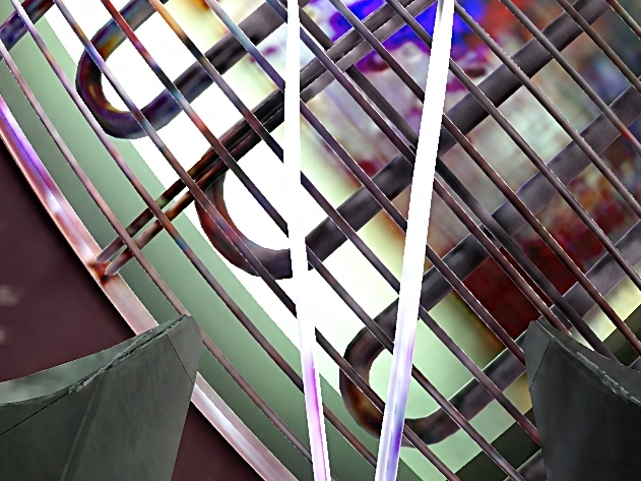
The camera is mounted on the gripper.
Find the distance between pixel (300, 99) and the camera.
209 mm

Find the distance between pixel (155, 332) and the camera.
134 mm

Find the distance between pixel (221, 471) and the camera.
221 mm

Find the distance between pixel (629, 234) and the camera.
218 mm

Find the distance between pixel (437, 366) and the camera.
376 mm

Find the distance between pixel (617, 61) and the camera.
195 mm

